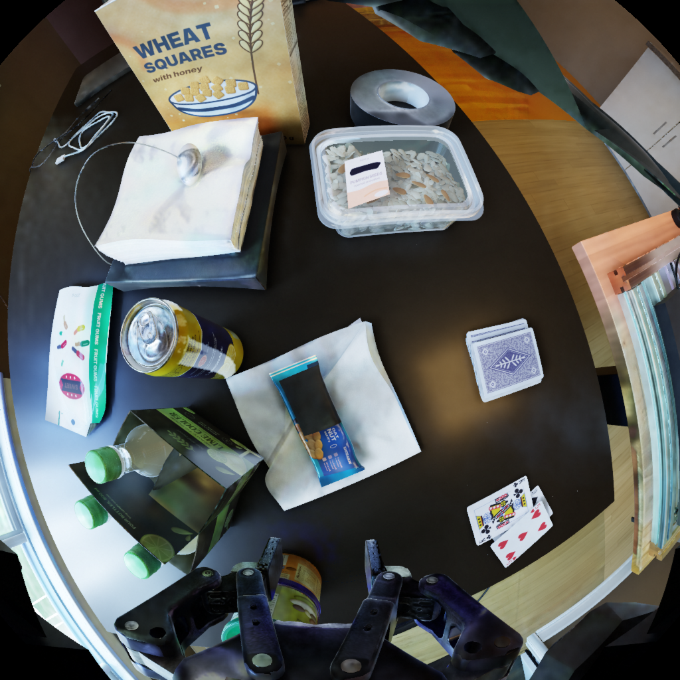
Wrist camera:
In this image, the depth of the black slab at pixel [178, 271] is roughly 30.7 cm.
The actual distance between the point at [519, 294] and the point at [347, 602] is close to 45.1 cm.
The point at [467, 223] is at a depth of 34.6 cm.
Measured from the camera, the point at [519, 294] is 33.3 cm away.
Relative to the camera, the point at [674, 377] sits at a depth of 28.3 cm.
